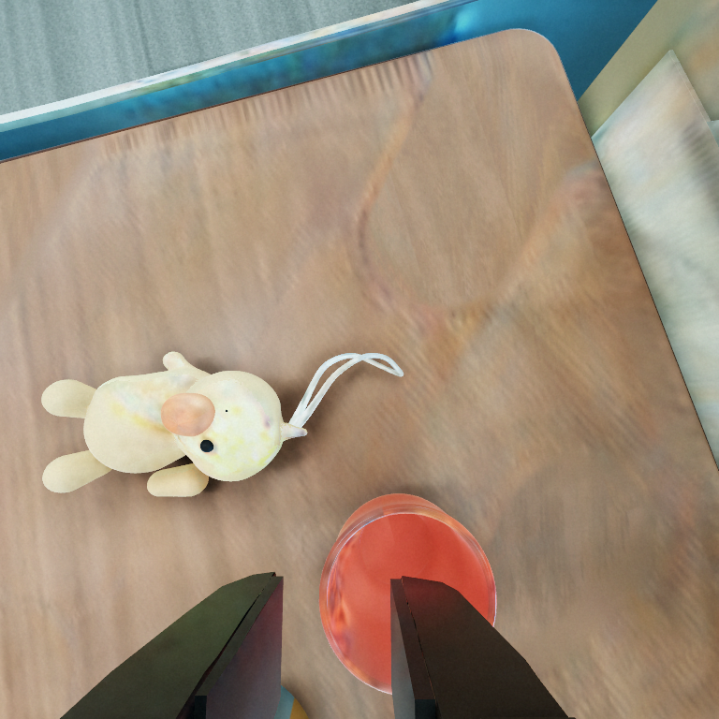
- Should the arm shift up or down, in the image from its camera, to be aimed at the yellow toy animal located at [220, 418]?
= up
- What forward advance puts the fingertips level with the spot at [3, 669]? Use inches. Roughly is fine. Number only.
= 2
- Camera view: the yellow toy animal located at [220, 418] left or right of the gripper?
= left
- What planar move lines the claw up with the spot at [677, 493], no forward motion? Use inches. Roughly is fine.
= right by 5, up by 1
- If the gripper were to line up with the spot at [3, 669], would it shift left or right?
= left
